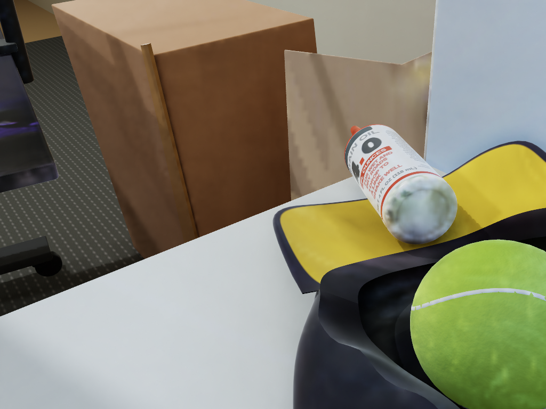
Q1. The white bottle at (384, 160) and the point at (158, 127): which one is nearer to the camera?
A1. The white bottle at (384, 160)

Q2. what is distance of the point at (110, 217) to the camera
(in inches)
A2. ~76.0 in

Q3. Give me the depth of the point at (395, 369). (in inches)
A3. ~8.1 in

Q4. What's the depth to the point at (175, 93)? (in inches)
A4. ~40.1 in

Q5. What's the distance to the point at (189, 7) from the camera position? (in inches)
A5. ~49.7 in

Q6. Compared with the point at (295, 119), is the point at (270, 136) closer to the camera? Yes or no?
A6. No

